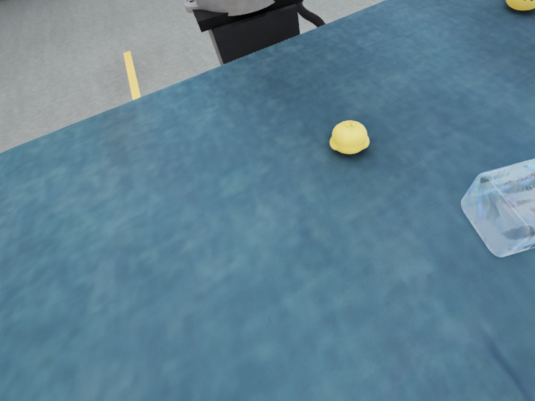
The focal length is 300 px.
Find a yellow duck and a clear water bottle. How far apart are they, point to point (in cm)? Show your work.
Yellow duck: pixel (354, 137), depth ~ 25.6 cm
Clear water bottle: pixel (519, 199), depth ~ 18.2 cm
Offset in the image plane ~ 9.7 cm
Depth offset = 25.6 - 18.2 = 7.4 cm
Total distance = sqrt(offset in the image plane**2 + depth offset**2) = sqrt(9.7**2 + 7.4**2) = 12.2 cm
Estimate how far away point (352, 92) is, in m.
0.330
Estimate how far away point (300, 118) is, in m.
0.313
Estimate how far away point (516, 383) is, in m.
0.166
